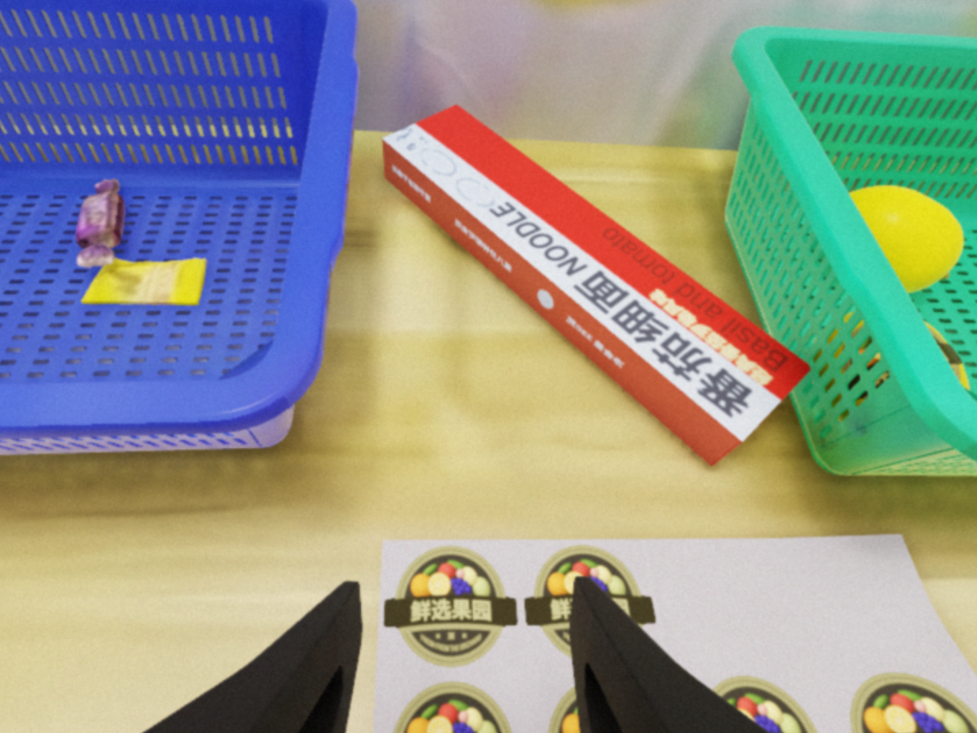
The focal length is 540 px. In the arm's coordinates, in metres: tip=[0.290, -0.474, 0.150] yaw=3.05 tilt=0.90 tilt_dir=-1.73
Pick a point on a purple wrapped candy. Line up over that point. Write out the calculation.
Purple wrapped candy: pixel (97, 228)
Going straight down, the gripper lands at: (441, 654)
Gap right in the image: about -0.208 m
Gap up in the image: about 0.203 m
Image right, in the arm's axes = (cos(yaw), sin(yaw)) = (cos(3.05), sin(3.05)) = (-0.996, 0.091)
Image up, in the arm's axes = (-sin(yaw), cos(yaw)) = (-0.091, -0.996)
Move = gap right * image right + gap up * image up = -0.208 * (-0.996, 0.091) + 0.203 * (-0.091, -0.996) = (0.189, -0.221) m
Target = tip + move = (0.290, -0.474) + (0.189, -0.221) = (0.479, -0.695) m
Distance to move = sqrt(0.189^2 + (-0.221)^2) = 0.291 m
Lined up to begin with (within 0.02 m)? 0.291 >= 0.02, so no
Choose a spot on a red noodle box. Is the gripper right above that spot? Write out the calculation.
Red noodle box: pixel (717, 397)
Going straight down, the gripper lands at: (441, 654)
Gap right in the image: about 0.125 m
Gap up in the image: about 0.114 m
Image right, in the arm's axes = (cos(yaw), sin(yaw)) = (cos(3.05), sin(3.05)) = (-0.996, 0.091)
Image up, in the arm's axes = (-sin(yaw), cos(yaw)) = (-0.091, -0.996)
Move = gap right * image right + gap up * image up = 0.125 * (-0.996, 0.091) + 0.114 * (-0.091, -0.996) = (-0.135, -0.102) m
Target = tip + move = (0.290, -0.474) + (-0.135, -0.102) = (0.155, -0.576) m
Distance to move = sqrt((-0.135)^2 + (-0.102)^2) = 0.169 m
Lined up (within 0.02 m)? 0.169 >= 0.02, so no
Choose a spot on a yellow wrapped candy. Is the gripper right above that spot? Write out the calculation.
Yellow wrapped candy: pixel (188, 275)
Going straight down, the gripper lands at: (441, 654)
Gap right in the image: about -0.154 m
Gap up in the image: about 0.182 m
Image right, in the arm's axes = (cos(yaw), sin(yaw)) = (cos(3.05), sin(3.05)) = (-0.996, 0.091)
Image up, in the arm's axes = (-sin(yaw), cos(yaw)) = (-0.091, -0.996)
Move = gap right * image right + gap up * image up = -0.154 * (-0.996, 0.091) + 0.182 * (-0.091, -0.996) = (0.137, -0.195) m
Target = tip + move = (0.290, -0.474) + (0.137, -0.195) = (0.427, -0.669) m
Distance to move = sqrt(0.137^2 + (-0.195)^2) = 0.238 m
Lined up (within 0.02 m)? 0.238 >= 0.02, so no
